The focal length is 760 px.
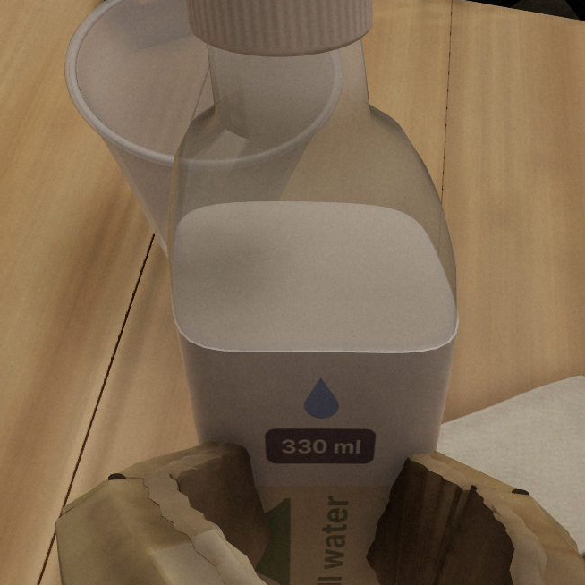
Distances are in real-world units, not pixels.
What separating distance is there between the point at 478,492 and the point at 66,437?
24.6 centimetres

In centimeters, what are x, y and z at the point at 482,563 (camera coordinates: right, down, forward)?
(3.2, 4.5, 12.8)

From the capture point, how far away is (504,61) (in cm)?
50.8

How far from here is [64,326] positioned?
1.223 feet

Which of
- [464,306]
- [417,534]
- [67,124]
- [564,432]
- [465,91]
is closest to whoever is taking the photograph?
[417,534]

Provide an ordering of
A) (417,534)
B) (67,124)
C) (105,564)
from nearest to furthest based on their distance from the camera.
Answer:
(105,564) < (417,534) < (67,124)

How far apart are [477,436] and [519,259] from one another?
123mm

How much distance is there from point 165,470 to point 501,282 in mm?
311

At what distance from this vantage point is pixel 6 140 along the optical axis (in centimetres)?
43.1

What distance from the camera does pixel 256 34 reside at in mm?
117

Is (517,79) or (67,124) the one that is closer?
(67,124)

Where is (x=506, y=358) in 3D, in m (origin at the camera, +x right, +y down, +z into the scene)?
(0.108, 0.033, 0.388)

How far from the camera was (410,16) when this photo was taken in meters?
0.52

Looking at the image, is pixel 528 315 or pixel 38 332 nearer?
pixel 38 332

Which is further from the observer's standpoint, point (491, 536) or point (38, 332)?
point (38, 332)

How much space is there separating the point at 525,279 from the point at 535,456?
112 mm

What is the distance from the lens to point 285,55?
0.391ft

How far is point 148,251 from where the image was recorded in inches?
15.94

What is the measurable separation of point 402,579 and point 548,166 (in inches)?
13.67

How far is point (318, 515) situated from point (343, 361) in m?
0.05

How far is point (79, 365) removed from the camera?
0.36 metres

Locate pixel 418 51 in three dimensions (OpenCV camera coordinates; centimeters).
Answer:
(8.4, -16.1, 50.5)

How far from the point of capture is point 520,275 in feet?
1.37
